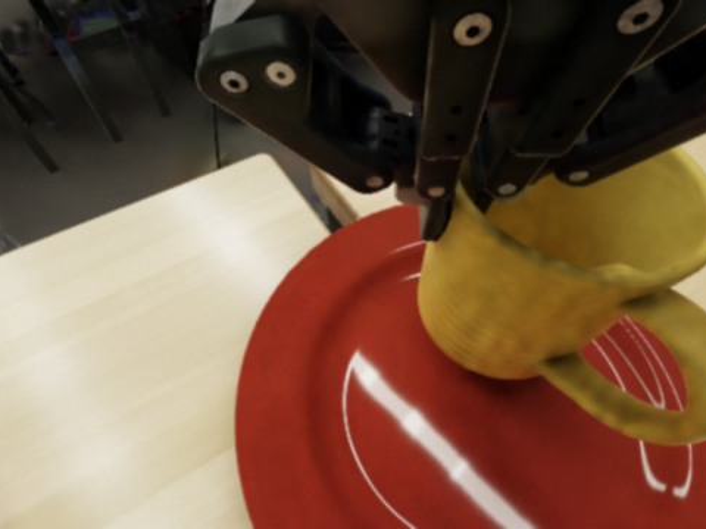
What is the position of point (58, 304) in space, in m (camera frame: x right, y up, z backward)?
(-0.193, -0.027, -0.271)

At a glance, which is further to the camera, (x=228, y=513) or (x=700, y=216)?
(x=228, y=513)

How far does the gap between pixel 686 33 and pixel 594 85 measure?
1.7 centimetres

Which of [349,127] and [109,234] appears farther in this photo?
[109,234]

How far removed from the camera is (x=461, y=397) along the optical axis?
9.03 inches

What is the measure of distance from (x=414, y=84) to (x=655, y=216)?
0.416ft

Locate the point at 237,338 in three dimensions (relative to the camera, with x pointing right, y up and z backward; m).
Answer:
(-0.072, -0.046, -0.258)

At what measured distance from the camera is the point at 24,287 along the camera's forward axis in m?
0.279

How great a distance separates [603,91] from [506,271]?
6.2cm

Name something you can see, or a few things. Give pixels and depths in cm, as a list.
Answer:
- yellow mug (568, 290): 12.3 cm

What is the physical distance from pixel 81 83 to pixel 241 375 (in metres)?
1.855

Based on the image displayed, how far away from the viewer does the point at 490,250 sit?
13.0cm

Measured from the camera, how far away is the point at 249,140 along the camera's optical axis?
182.6 centimetres

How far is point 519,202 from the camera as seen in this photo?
20.8 centimetres

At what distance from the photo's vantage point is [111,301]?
10.74 inches

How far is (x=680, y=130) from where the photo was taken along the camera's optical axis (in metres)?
0.097

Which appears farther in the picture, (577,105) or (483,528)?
(483,528)

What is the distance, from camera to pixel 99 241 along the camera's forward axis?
30.1cm
